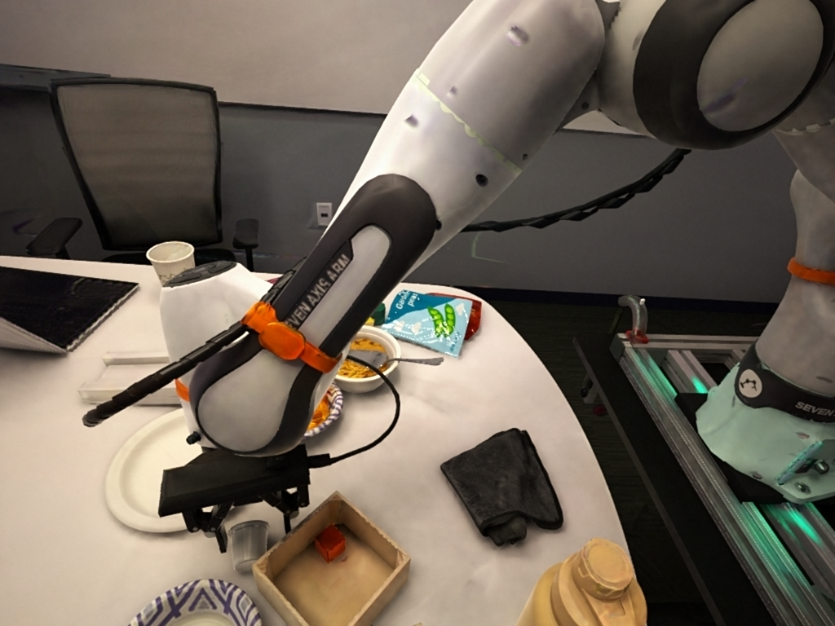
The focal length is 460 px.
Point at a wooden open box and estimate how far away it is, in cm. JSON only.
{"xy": [333, 594], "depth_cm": 56.4}
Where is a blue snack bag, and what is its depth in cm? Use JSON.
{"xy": [409, 315], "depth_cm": 99.0}
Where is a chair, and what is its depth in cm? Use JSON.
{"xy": [152, 169], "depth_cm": 164.2}
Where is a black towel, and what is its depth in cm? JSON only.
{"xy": [509, 491], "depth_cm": 64.8}
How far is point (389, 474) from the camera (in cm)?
70.9
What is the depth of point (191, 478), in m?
0.43
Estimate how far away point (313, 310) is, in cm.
32.0
